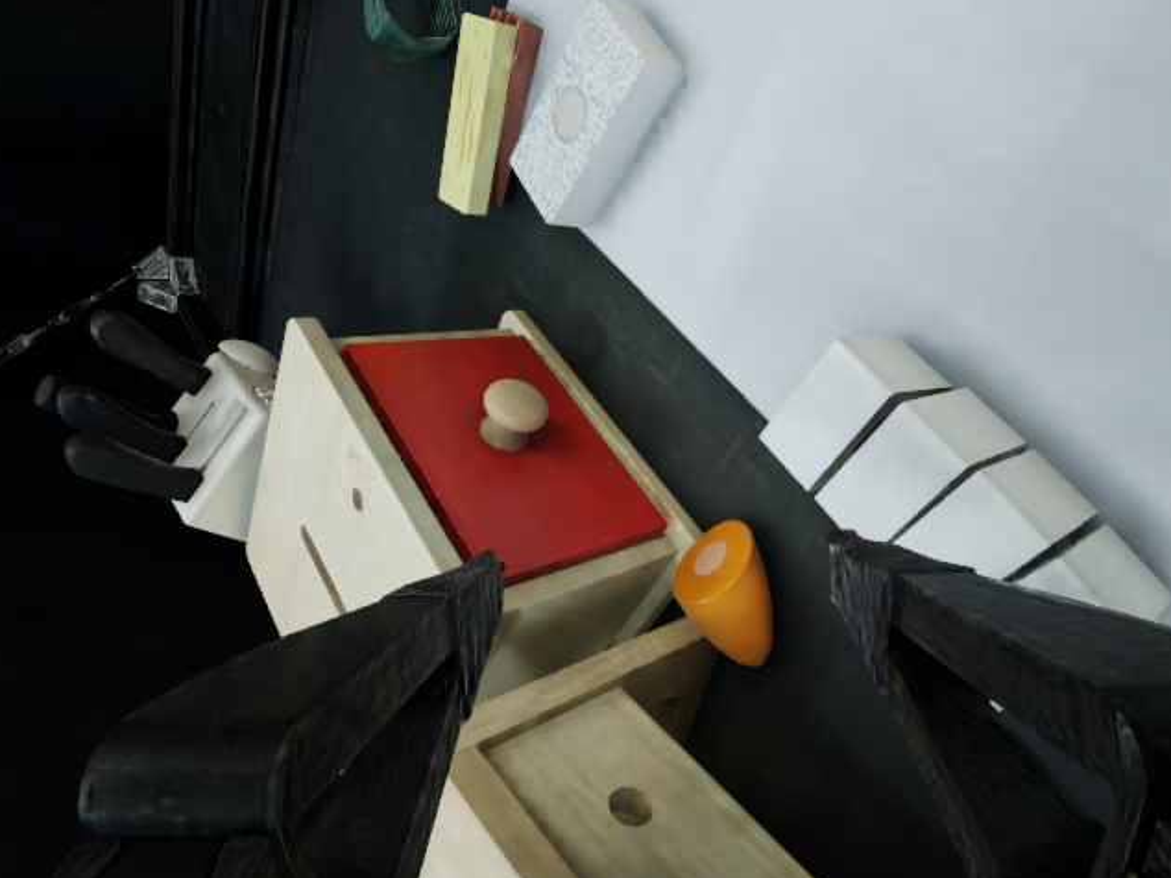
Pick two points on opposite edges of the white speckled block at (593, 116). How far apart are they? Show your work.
Physical size ~ 4.4 cm
Endpoints: (543, 91), (644, 141)
Apparent size = sqrt((644 - 543)**2 + (141 - 91)**2) = 113 px
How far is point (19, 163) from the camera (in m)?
0.613
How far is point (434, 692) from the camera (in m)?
0.124
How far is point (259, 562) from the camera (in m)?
0.352
